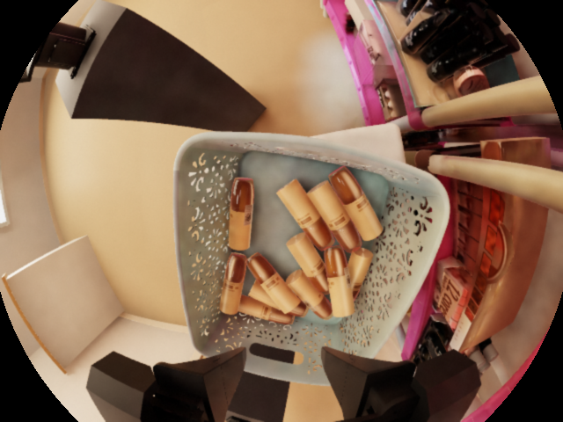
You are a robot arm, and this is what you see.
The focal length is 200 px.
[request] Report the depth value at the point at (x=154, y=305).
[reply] Roughly 44.5in from the viewpoint.
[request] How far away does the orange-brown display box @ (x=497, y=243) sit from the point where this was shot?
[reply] It's 5.6in away.
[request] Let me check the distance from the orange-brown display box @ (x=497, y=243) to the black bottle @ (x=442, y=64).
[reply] Close to 9.9in.
